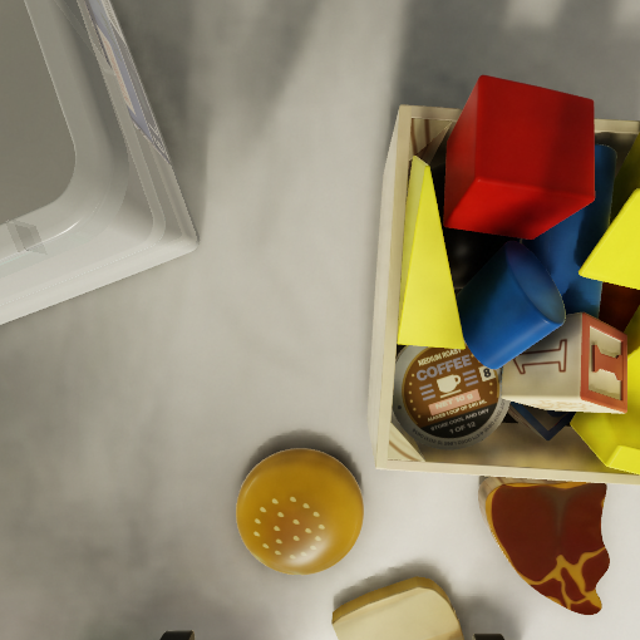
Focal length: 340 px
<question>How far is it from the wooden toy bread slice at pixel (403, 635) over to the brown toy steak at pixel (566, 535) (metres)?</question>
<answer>approx 0.107 metres</answer>
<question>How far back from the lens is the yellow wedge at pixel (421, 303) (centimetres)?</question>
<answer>I'd say 11.6 centimetres.</answer>
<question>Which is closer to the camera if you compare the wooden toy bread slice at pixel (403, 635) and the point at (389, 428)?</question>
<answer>It looks like the point at (389, 428) is nearer.</answer>
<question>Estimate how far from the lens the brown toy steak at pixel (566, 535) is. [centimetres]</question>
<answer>16.4 centimetres or so.</answer>
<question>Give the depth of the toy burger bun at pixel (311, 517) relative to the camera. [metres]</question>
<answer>About 0.173 metres.</answer>
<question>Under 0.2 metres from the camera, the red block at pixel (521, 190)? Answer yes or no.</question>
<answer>yes</answer>
